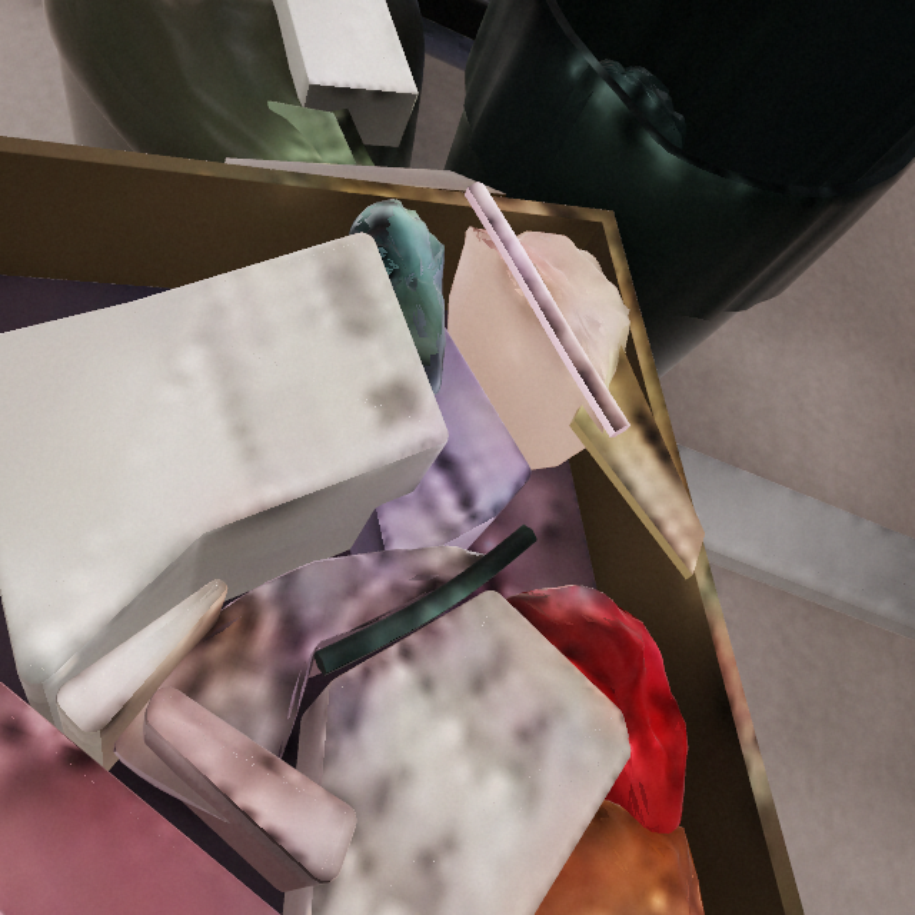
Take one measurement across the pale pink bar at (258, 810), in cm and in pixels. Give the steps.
Physical size ≈ 5.7 cm
Opposite edges: (142, 732), (342, 867)
Size in the image = √((342 − 142)² + (867 − 732)²) = 241 px
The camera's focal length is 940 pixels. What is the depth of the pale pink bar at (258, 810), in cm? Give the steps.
Depth = focal length × physical size ÷ size in the image = 940 × 5.7 ÷ 241 = 22.2 cm
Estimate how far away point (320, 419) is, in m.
0.250
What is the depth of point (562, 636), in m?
0.278
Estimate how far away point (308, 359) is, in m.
0.256
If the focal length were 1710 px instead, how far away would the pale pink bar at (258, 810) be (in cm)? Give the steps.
Depth = focal length × physical size ÷ size in the image = 1710 × 5.7 ÷ 241 = 40.4 cm
